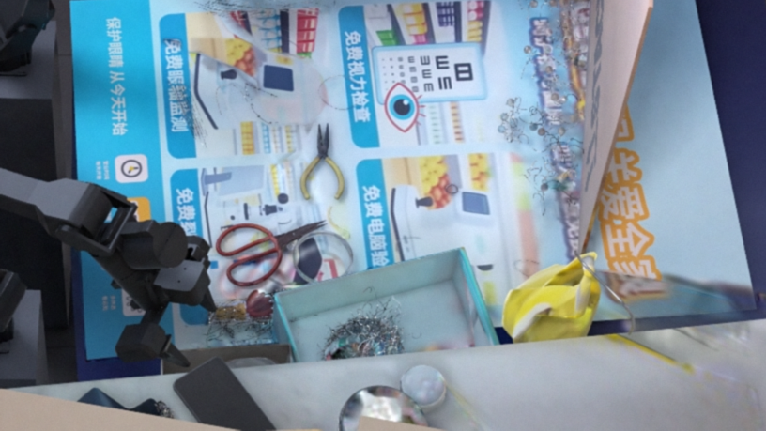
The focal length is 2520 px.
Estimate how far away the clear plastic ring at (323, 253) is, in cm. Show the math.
True span ≈ 8.7 cm
Edge pixels: (293, 262), (350, 247)
Span in pixels = √((350 − 293)² + (262 − 247)²) = 59 px
Distance from the camera = focal length × true span ÷ span in pixels = 2520 × 8.7 ÷ 59 = 371.6 cm
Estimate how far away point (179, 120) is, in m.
3.730
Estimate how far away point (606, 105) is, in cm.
352.6
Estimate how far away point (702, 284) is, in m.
3.680
